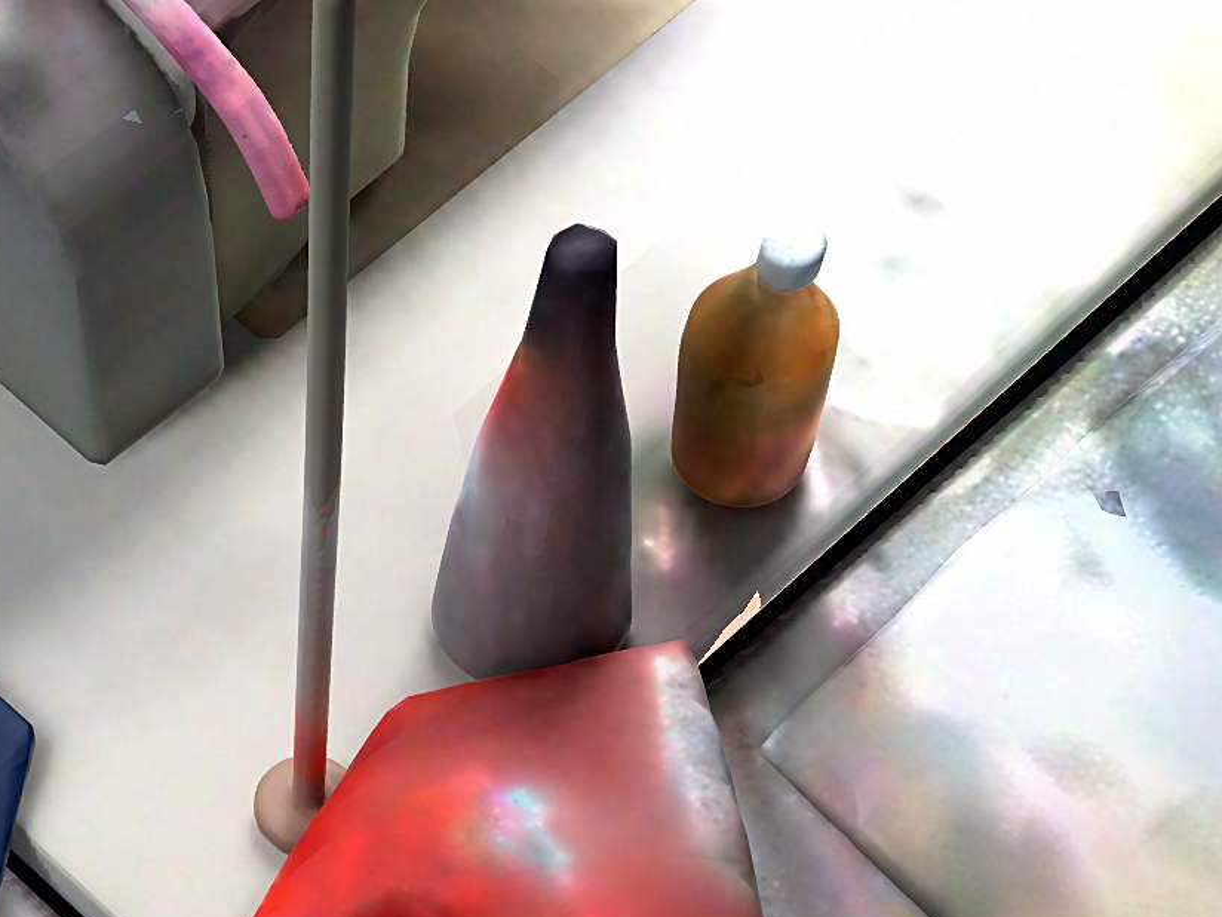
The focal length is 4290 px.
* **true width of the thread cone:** 0.08 meters
